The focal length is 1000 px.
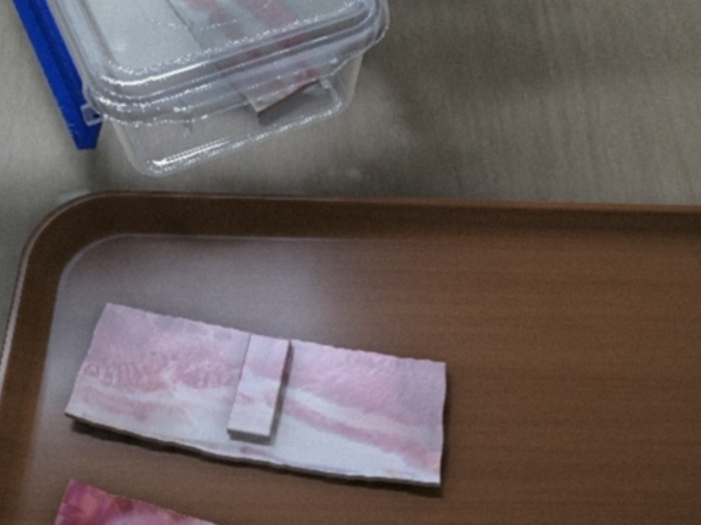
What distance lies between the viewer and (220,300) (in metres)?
0.45

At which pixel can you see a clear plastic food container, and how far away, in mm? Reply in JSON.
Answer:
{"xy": [208, 125], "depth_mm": 458}

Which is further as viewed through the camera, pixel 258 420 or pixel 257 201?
pixel 257 201

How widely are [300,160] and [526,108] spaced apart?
121 millimetres

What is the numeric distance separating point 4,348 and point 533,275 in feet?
0.77

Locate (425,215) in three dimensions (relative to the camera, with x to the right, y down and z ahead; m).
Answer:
(0.035, -0.022, 0.466)

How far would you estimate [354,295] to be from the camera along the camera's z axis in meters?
0.45

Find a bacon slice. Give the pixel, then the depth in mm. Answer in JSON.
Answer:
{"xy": [278, 377], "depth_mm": 417}

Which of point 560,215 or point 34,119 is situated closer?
point 560,215

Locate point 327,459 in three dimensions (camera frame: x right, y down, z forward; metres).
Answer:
(-0.009, 0.079, 0.404)

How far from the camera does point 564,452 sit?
1.363 feet

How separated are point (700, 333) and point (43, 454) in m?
0.29

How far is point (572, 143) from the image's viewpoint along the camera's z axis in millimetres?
506

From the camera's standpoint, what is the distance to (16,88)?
20.05 inches

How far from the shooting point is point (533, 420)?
1.385 ft

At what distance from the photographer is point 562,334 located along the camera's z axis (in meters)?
0.44

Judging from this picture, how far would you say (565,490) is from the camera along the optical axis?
0.41 m

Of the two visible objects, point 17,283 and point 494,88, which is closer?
point 17,283

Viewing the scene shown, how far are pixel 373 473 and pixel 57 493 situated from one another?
126mm
